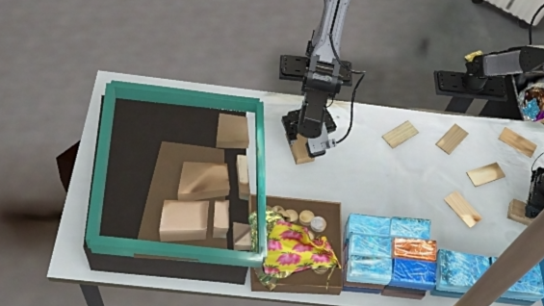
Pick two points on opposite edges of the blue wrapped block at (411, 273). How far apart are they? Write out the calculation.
Real size ≈ 10.1 cm
Opposite edges: (392, 271), (435, 277)
Size in the image = √((435 − 392)² + (277 − 271)²) = 43 px
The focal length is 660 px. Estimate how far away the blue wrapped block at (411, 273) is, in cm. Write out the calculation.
Distance = focal length × real size / size in the image = 660 × 10.1 / 43 = 155.0 cm
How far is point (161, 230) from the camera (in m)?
1.350
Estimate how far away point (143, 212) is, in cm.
145.7
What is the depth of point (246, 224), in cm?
142.8
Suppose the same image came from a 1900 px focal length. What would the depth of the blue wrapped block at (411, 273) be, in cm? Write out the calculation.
Distance = focal length × real size / size in the image = 1900 × 10.1 / 43 = 446.3 cm
